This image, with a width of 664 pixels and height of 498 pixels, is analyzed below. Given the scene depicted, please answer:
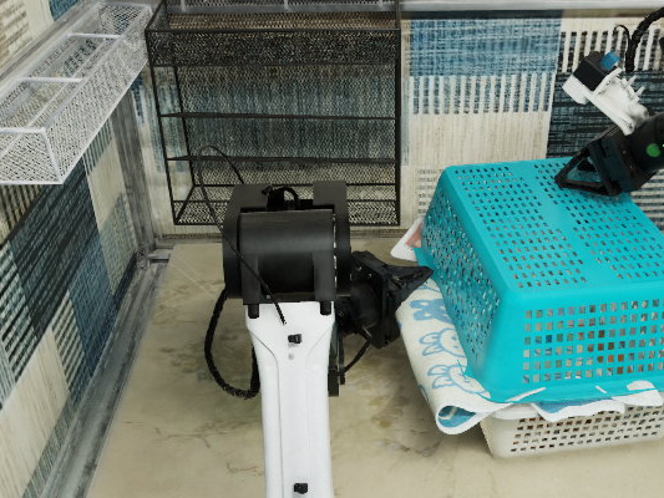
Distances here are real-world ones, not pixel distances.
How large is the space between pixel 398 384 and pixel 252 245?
463 mm

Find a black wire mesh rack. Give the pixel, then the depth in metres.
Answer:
(148, 31), 0.979 metres

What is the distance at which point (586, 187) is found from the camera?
2.961 ft

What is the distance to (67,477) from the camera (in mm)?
927

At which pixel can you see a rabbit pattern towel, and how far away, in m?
(462, 402), 0.764 m

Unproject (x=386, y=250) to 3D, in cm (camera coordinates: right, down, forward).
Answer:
(8.4, 0.3, 122.7)

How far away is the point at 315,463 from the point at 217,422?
1.265 feet

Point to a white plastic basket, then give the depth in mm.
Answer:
[506,431], 814 mm

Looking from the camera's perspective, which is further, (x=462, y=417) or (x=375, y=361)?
(x=375, y=361)

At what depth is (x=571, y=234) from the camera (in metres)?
0.84

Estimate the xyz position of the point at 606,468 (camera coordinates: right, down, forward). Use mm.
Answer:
(290, 233, 845)

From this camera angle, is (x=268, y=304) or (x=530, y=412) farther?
(x=530, y=412)

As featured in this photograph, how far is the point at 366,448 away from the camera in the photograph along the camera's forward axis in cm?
88.0

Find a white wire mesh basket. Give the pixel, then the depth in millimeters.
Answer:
(20,130), 679 millimeters

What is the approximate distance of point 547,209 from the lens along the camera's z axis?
34.82 inches

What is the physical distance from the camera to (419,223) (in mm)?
1038

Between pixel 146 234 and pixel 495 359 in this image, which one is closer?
pixel 495 359

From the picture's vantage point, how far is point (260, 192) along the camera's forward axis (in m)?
0.62

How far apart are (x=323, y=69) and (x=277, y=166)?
17.4 cm

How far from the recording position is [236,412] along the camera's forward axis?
0.94 m

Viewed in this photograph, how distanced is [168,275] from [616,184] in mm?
650
